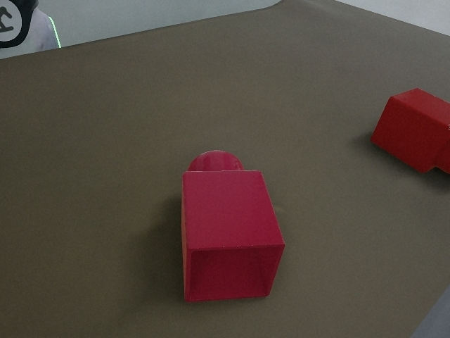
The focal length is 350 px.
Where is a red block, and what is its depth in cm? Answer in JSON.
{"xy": [235, 246], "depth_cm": 10.9}
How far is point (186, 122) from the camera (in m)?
0.220
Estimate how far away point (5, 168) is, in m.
0.172
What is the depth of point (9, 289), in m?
0.125
